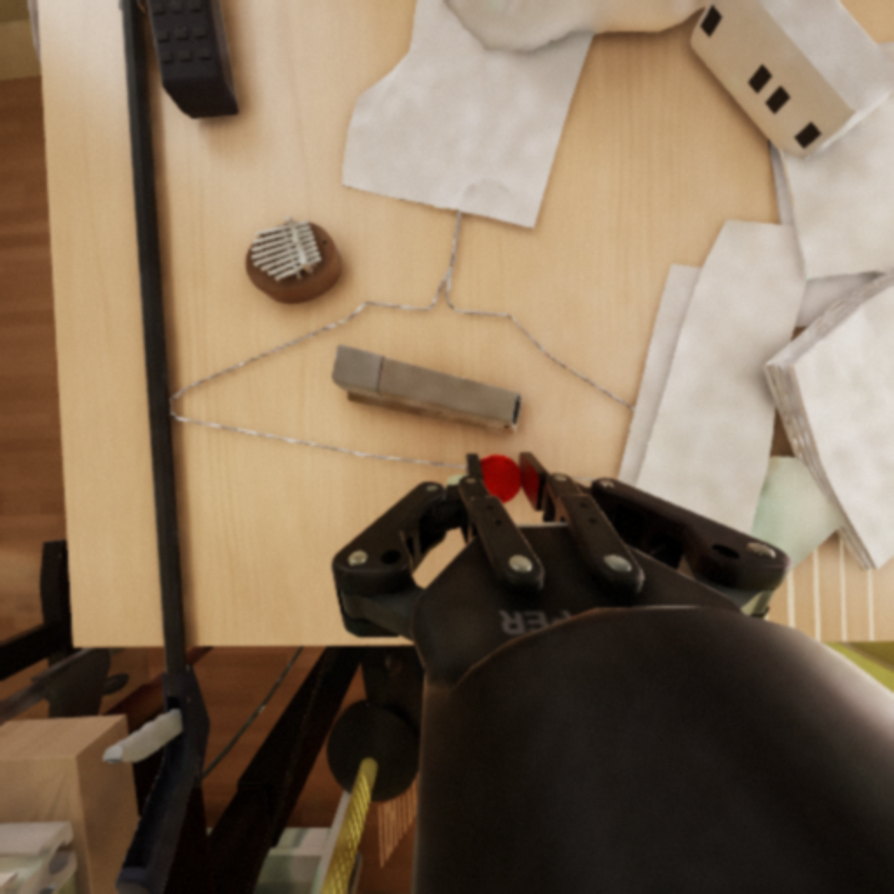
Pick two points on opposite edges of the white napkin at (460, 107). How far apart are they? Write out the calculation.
Actual size ≈ 15.2 cm
Edge pixels: (370, 88), (562, 129)
Size in pixels = √((562 − 370)² + (129 − 88)²) = 196 px
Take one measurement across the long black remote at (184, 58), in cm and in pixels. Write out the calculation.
Actual size ≈ 5.1 cm
Edge pixels: (159, 63), (228, 51)
Size in pixels = √((228 − 159)² + (63 − 51)²) = 70 px
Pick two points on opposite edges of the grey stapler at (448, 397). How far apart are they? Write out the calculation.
Actual size ≈ 12.2 cm
Edge pixels: (333, 369), (518, 415)
Size in pixels = √((518 − 333)² + (415 − 369)²) = 191 px
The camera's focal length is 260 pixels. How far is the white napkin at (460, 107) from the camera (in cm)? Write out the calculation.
Distance from the camera = focal length × actual size ÷ size in pixels = 260 × 15.2 ÷ 196 = 20.2 cm
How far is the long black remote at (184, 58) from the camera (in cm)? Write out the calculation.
Distance from the camera = focal length × actual size ÷ size in pixels = 260 × 5.1 ÷ 70 = 18.9 cm
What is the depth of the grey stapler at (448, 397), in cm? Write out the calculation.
Distance from the camera = focal length × actual size ÷ size in pixels = 260 × 12.2 ÷ 191 = 16.6 cm
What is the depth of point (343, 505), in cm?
21.5
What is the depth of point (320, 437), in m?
0.216
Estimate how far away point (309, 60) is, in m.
0.214
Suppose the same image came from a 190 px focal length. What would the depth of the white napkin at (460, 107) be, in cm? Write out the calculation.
Distance from the camera = focal length × actual size ÷ size in pixels = 190 × 15.2 ÷ 196 = 14.7 cm
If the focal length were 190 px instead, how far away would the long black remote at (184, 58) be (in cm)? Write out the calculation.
Distance from the camera = focal length × actual size ÷ size in pixels = 190 × 5.1 ÷ 70 = 13.8 cm
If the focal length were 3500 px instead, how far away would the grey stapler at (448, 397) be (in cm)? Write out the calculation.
Distance from the camera = focal length × actual size ÷ size in pixels = 3500 × 12.2 ÷ 191 = 223.6 cm
